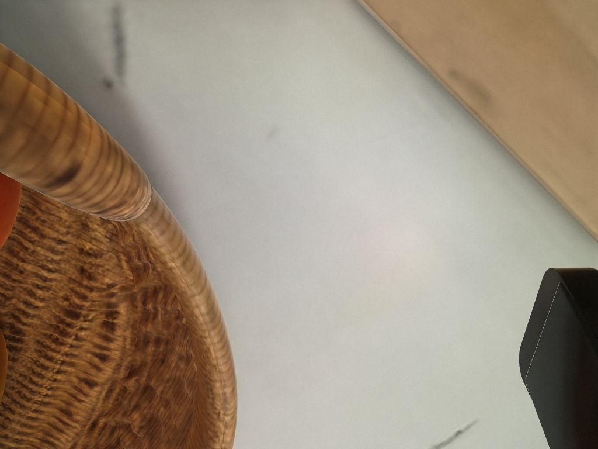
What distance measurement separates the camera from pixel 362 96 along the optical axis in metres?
0.235

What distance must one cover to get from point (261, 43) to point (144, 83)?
0.047m

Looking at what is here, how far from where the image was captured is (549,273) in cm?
8.1

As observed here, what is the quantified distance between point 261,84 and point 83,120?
12.3 cm

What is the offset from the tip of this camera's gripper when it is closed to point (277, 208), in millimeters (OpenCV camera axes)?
(-2, -12, 152)

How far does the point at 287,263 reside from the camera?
0.865 ft

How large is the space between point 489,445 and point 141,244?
232mm

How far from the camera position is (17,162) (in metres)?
0.105

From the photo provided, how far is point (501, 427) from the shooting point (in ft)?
1.077

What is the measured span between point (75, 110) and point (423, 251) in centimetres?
19.2

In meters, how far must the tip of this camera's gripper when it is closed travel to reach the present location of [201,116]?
0.142

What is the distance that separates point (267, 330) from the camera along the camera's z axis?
0.911ft

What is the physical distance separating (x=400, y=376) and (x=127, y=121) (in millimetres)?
186

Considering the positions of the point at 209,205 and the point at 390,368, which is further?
the point at 390,368

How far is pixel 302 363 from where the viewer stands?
0.289 metres

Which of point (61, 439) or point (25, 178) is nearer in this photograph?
point (25, 178)

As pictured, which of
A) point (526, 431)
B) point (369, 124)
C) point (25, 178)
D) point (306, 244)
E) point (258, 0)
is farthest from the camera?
point (526, 431)

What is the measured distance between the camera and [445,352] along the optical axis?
299mm

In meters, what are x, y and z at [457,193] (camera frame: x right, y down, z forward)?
(0.071, -0.014, 0.260)

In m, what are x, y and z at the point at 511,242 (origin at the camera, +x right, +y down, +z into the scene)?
(0.101, 0.008, 0.275)

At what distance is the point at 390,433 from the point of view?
31.8cm

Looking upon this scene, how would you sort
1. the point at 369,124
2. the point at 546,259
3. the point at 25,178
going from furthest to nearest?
the point at 546,259 → the point at 369,124 → the point at 25,178

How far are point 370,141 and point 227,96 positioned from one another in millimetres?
62

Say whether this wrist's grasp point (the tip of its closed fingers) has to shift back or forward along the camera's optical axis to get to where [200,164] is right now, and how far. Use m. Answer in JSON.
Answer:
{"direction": "forward", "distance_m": 0.139}

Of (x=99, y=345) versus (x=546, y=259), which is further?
(x=546, y=259)

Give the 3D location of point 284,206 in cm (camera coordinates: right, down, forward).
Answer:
(-0.6, -0.8, 25.1)

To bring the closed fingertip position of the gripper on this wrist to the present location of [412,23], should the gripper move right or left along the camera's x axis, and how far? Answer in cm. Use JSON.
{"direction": "right", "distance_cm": 4.8}
